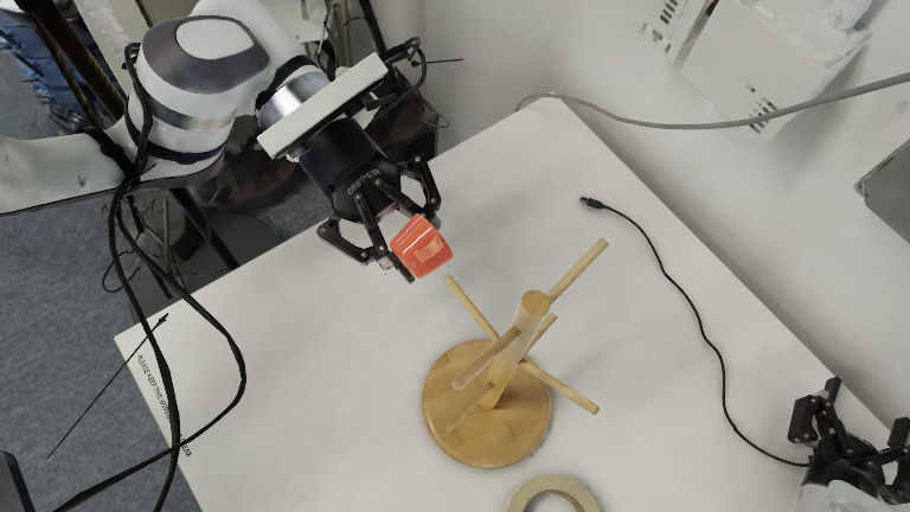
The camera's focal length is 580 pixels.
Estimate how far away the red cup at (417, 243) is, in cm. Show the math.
Actual size ≈ 5.1 cm
Edge pixels: (404, 227), (437, 267)
Apparent size = √((437 - 404)² + (267 - 227)²) = 52 px
Distance = focal length · actual size / apparent size = 580 · 5.1 / 52 = 56.9 cm
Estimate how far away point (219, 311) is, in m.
0.787
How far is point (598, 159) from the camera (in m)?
0.937
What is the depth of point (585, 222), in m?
0.884
